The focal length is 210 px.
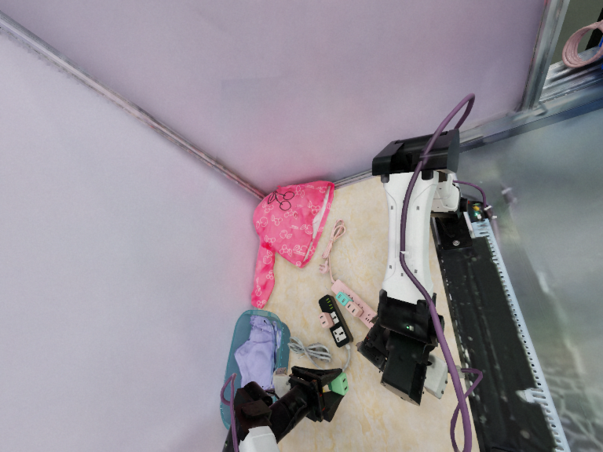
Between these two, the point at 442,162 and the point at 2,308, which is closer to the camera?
the point at 442,162

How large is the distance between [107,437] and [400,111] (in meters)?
1.18

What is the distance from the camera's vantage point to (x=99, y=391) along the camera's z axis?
1.702 ft

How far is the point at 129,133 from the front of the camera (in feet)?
2.25

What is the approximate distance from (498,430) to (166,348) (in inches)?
33.37

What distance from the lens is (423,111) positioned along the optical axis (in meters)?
0.66

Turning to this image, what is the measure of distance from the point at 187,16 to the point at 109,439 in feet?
3.35

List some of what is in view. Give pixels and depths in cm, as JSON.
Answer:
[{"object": "black power strip", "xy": [342, 337], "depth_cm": 65.0}, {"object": "green plug", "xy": [339, 388], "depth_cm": 50.6}, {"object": "bundled grey cable", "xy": [321, 351], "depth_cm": 68.4}, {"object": "pink power strip", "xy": [337, 286], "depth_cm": 72.6}, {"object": "coral pink patterned garment", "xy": [285, 215], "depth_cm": 97.1}]

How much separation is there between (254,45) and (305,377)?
2.687 feet

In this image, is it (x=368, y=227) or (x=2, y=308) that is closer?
(x=2, y=308)

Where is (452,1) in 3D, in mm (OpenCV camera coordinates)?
(313, -466, 440)

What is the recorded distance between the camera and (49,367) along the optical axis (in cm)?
46.6

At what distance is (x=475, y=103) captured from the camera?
2.077 feet

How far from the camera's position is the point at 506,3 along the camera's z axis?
438 mm

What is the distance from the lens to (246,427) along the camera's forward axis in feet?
1.15

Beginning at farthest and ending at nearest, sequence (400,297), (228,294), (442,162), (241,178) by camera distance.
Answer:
(241,178) > (228,294) > (400,297) > (442,162)

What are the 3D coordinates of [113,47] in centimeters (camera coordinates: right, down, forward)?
(-48.6, -46.2, 54.9)

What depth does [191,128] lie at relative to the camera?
0.77 meters
